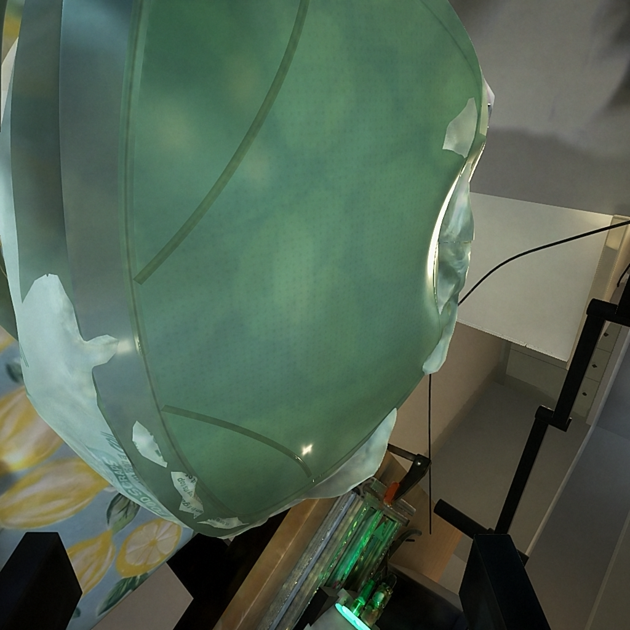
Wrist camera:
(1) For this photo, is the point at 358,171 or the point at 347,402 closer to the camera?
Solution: point at 358,171
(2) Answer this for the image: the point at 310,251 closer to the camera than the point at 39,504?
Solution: Yes.
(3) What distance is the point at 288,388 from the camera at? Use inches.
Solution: 7.3
